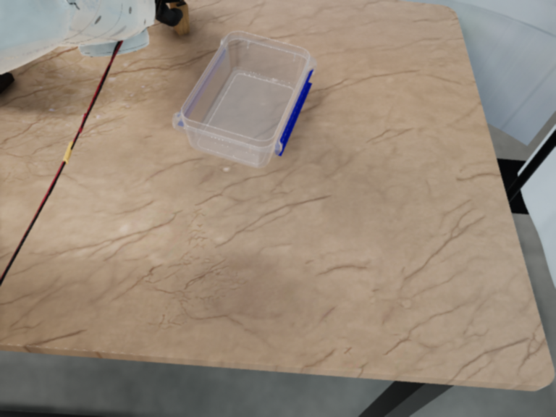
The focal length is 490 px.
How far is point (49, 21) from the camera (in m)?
0.234
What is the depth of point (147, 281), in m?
0.550
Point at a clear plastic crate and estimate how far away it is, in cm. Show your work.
Pixel: (221, 106)
Opposite edges: (200, 78), (296, 118)
Apparent size = sqrt((296 - 200)^2 + (118 - 78)^2) = 104 px
Physical size: about 14.0 cm
Distance from the camera = focal length * physical size / apparent size = 490 * 14.0 / 104 = 66.0 cm
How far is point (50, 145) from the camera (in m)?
0.647
